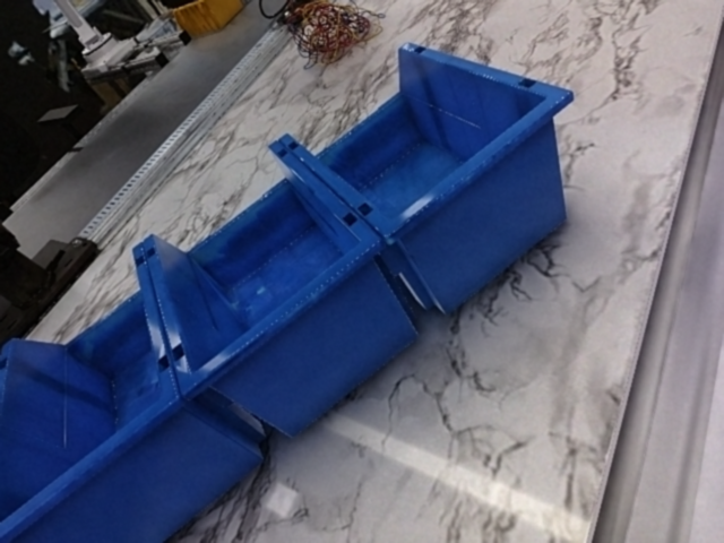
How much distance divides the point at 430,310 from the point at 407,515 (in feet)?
0.500

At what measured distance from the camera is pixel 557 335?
32.7 centimetres

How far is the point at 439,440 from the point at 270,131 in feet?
1.815

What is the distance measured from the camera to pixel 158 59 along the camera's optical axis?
49.21 inches

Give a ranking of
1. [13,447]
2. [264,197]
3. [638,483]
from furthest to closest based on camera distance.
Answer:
[264,197] > [13,447] > [638,483]

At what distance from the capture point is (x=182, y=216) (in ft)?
2.214

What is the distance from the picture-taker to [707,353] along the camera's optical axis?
0.291 metres

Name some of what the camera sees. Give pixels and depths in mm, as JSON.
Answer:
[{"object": "blue bin", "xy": [236, 330], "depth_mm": 442}, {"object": "yellow bin", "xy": [189, 18], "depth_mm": 1274}]

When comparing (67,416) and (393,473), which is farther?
(67,416)

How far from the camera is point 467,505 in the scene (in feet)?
0.937

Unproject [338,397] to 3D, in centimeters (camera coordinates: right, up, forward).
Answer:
(-1.8, -9.7, 36.6)

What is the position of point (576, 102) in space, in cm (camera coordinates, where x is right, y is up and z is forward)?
(21.0, 16.6, 46.6)

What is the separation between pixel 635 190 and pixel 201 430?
1.203 ft

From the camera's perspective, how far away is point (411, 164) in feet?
1.686

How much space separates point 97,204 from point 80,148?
14.37 inches

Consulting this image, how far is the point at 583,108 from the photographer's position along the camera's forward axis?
0.456 metres

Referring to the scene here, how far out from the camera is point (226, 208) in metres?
0.634

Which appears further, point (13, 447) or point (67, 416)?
point (67, 416)
